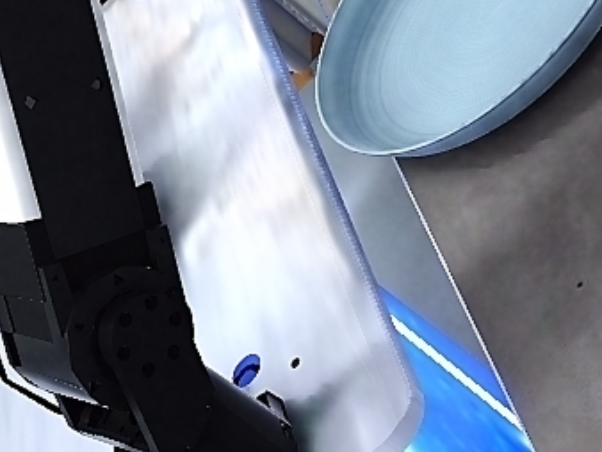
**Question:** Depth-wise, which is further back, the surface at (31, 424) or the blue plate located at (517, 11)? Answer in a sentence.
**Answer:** The surface at (31, 424), it's more distant.

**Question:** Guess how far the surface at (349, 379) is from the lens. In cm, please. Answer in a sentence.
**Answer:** It's 59.0cm away.

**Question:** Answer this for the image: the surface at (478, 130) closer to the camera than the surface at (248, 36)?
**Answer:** Yes.

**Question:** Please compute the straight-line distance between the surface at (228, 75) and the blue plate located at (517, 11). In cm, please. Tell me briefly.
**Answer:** Close to 24.7cm.

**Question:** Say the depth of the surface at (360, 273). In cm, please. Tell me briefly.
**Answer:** 63.2cm from the camera.

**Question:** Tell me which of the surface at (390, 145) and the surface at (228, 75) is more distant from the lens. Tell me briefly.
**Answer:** Probably the surface at (228, 75).

